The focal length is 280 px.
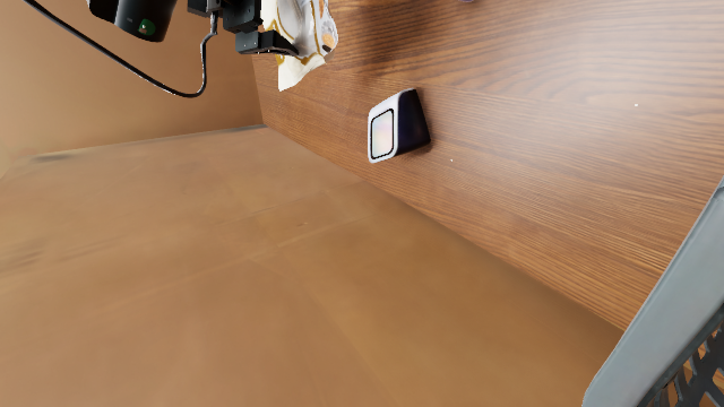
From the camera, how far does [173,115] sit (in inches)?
40.08

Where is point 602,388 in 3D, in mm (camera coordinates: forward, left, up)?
(126, -108, -83)

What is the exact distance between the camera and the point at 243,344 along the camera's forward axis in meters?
0.32

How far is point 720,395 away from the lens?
0.510 ft

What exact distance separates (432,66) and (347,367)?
457 mm

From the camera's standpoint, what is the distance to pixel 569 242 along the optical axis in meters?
0.38

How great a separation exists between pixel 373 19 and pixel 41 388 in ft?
2.24

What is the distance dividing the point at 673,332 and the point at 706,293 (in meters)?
0.02

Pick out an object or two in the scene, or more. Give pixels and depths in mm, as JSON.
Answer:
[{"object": "barcode scanner", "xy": [398, 114], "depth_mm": 473}]

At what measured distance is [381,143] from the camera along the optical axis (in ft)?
1.75

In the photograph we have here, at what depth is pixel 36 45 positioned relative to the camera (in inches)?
30.36

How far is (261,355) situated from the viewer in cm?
31.0

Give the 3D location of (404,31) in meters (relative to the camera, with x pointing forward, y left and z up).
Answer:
(0.489, -0.074, 0.301)

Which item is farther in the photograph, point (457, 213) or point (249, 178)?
point (249, 178)

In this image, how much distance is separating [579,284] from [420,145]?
31.0 centimetres

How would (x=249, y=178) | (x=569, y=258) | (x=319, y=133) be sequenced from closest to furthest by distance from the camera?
1. (x=569, y=258)
2. (x=249, y=178)
3. (x=319, y=133)

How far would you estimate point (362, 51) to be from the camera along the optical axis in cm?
58.9

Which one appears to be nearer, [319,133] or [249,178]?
[249,178]
